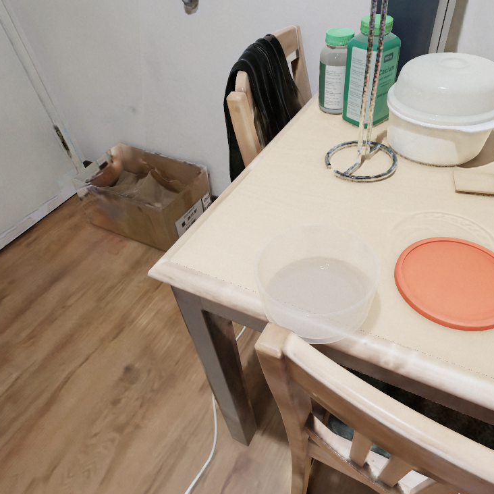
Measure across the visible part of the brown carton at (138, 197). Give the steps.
Real size ≈ 41.3 cm
Edge pixels: (124, 236), (156, 153)
Size in pixels = √((156 − 124)² + (236 − 153)²) = 89 px
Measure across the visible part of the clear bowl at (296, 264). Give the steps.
Real size ≈ 15.1 cm
Edge pixels: (260, 247), (369, 309)
Size in pixels = √((369 − 260)² + (309 − 247)²) = 125 px
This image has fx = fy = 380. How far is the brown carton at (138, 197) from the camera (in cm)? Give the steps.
Depth = focal length × real size / size in pixels = 380 × 41.3 / 89 = 176.3 cm
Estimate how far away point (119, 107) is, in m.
1.697
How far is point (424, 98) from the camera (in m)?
0.640
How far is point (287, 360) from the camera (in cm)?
36.0
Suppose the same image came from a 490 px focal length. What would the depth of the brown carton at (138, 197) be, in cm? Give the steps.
Depth = focal length × real size / size in pixels = 490 × 41.3 / 89 = 227.4 cm
